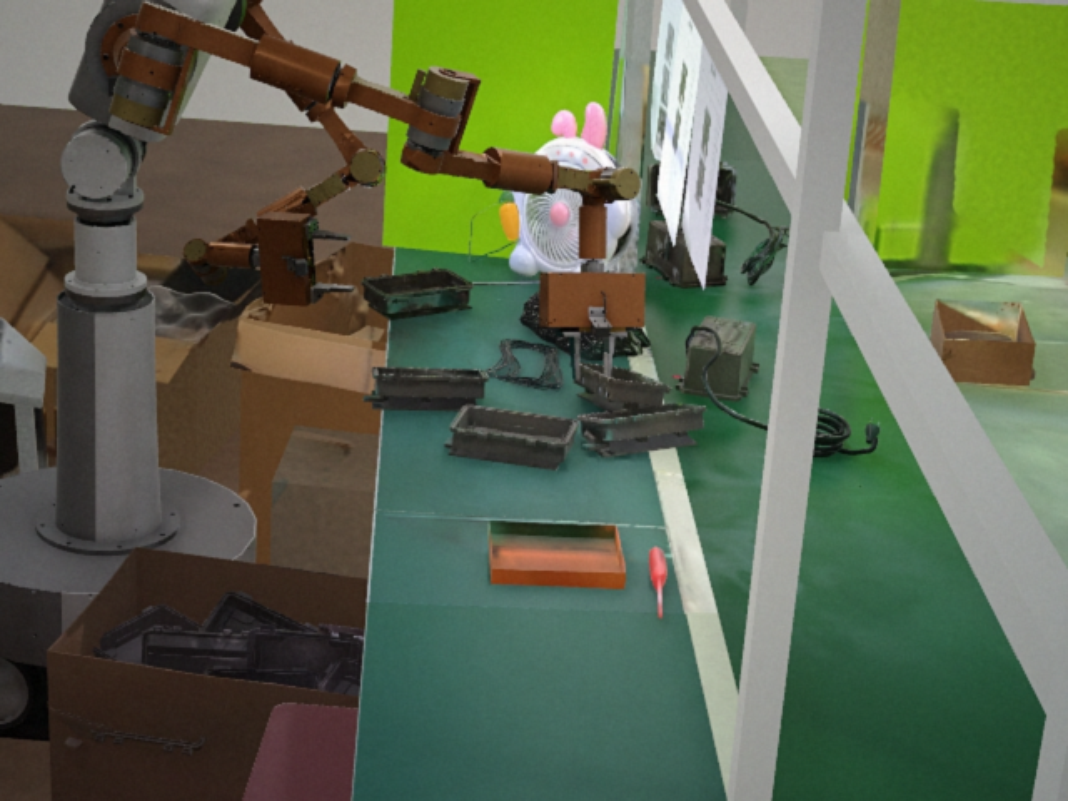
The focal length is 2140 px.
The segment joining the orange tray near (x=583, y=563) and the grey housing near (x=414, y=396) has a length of 0.6 m.
